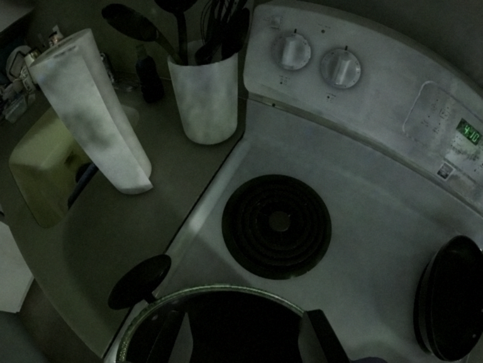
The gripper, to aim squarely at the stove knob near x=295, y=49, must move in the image up.
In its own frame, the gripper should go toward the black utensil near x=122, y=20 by 186 mm left and 292 mm up.
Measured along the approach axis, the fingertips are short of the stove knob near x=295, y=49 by 187 mm.
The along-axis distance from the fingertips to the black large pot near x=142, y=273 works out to 118 mm.
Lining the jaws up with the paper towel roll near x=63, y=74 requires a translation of 187 mm left and 161 mm up.
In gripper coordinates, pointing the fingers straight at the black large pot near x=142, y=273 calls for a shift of 107 mm left and 49 mm down.
